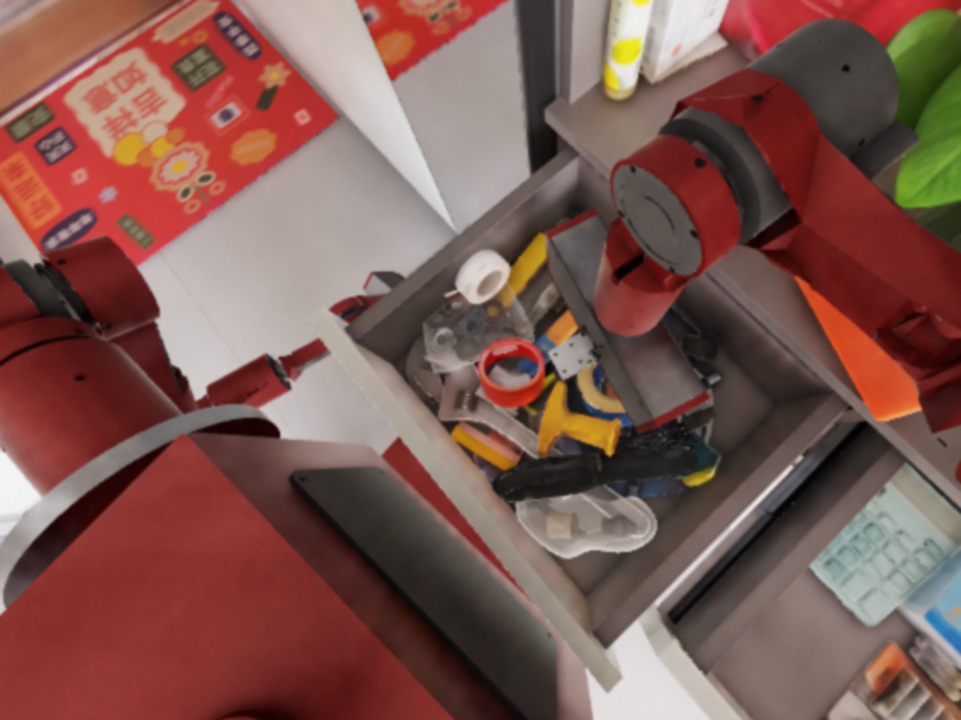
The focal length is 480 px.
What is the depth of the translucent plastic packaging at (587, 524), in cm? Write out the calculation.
Real size ≈ 12.8 cm
Edges: (524, 529), (657, 520)
Size in the image = √((657 − 524)² + (529 − 520)²) = 133 px
Depth = focal length × real size / size in the image = 480 × 12.8 / 133 = 46.2 cm
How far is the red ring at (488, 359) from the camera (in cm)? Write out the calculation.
Real size ≈ 7.2 cm
Edges: (511, 339), (511, 407)
Size in the image = 407 − 339 = 68 px
Depth = focal length × real size / size in the image = 480 × 7.2 / 68 = 50.8 cm
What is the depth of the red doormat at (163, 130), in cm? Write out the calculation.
Real size ≈ 100.7 cm
Edges: (23, 229), (278, 50)
Size in the image = √((278 − 23)² + (229 − 50)²) = 312 px
Depth = focal length × real size / size in the image = 480 × 100.7 / 312 = 154.9 cm
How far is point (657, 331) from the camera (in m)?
0.333
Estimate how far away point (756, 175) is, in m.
0.175
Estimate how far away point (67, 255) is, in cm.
39.8
